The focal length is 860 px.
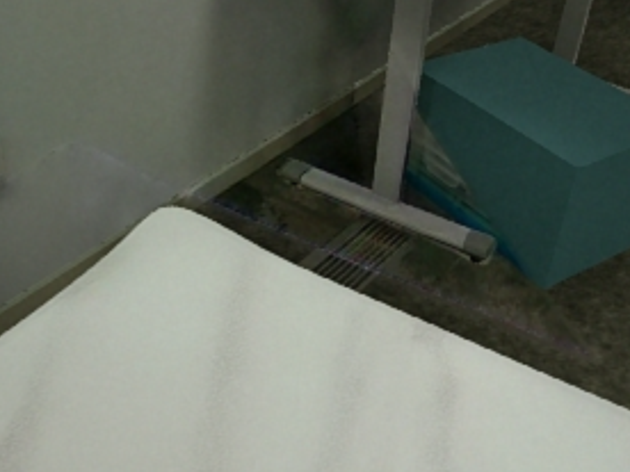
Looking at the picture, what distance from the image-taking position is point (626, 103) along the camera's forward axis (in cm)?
174.9

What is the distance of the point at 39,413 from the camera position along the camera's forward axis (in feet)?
1.522

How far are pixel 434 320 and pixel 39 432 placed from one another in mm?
1222

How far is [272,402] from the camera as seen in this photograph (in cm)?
47.7

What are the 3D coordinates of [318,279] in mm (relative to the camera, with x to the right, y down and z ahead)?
(3, 29, 565)

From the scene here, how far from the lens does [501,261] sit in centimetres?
177.5

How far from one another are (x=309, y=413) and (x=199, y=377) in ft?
0.221

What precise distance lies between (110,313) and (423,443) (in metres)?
0.207

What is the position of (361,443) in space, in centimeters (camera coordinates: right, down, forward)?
(2.6, 11.2, 45.6)

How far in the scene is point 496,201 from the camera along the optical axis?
5.722 feet

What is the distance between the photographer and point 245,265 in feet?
1.880

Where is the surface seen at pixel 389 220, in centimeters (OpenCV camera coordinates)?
(16.0, -3.4, 182.2)

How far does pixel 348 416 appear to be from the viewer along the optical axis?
0.471 metres

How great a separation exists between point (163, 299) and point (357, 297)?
123 mm

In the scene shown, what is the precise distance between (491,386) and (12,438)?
264mm

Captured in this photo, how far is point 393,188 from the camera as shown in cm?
182.5

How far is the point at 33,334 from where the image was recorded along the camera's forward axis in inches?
20.17

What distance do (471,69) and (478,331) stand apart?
0.589 m
